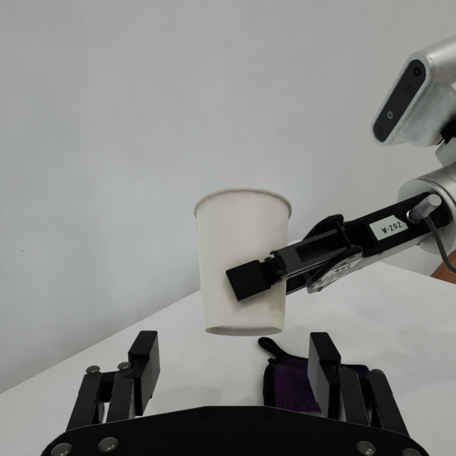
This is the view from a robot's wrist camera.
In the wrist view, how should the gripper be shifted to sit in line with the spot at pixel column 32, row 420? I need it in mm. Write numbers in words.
Two hundred seven millimetres left, one hundred ninety-six millimetres down
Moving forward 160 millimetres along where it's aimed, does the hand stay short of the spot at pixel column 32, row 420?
Yes
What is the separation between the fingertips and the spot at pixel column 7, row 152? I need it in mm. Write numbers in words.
Three hundred sixty-four millimetres
